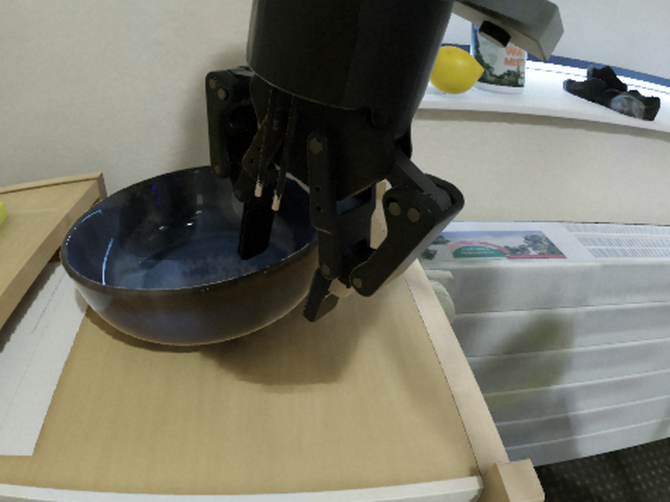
The point at [645, 127] lies at roughly 603 mm from the camera.
Between the point at [189, 490] and the point at [559, 488], the distance is 997 mm.
Taking depth into account, the point at [432, 385] and the point at [645, 127] are 604 mm apart.
The range from the camera to the point at [255, 217] is 256 mm.
In this image, the depth of the point at [355, 142] is roughly 184 mm.
